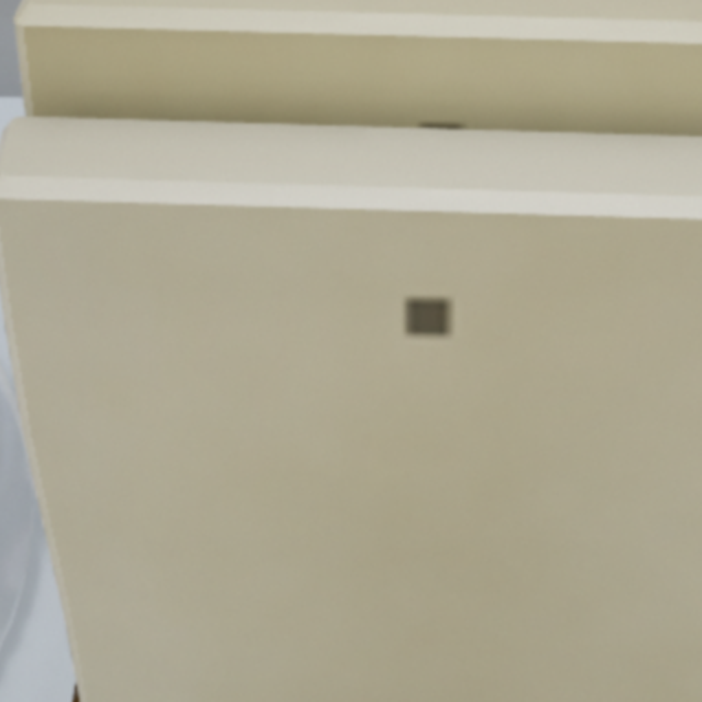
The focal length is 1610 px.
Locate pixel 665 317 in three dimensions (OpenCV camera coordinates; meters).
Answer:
(0.018, -0.002, 0.092)

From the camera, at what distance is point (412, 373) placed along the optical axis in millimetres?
95

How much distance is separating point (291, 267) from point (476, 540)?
0.074ft

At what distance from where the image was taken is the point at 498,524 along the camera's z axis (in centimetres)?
10.1

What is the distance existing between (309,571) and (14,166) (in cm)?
3.2

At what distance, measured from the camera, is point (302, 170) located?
0.091 metres

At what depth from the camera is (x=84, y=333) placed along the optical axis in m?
0.095

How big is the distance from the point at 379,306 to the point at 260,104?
0.046ft

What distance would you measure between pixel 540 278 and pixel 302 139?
16 millimetres

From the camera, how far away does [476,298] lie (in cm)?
9.2

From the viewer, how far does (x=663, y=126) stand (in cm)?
9.5

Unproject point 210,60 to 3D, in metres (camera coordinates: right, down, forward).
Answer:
(-0.008, -0.016, 0.095)

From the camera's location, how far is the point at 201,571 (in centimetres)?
10.5

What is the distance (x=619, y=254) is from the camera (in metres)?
0.090

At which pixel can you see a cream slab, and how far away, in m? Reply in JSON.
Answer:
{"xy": [582, 452], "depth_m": 0.098}
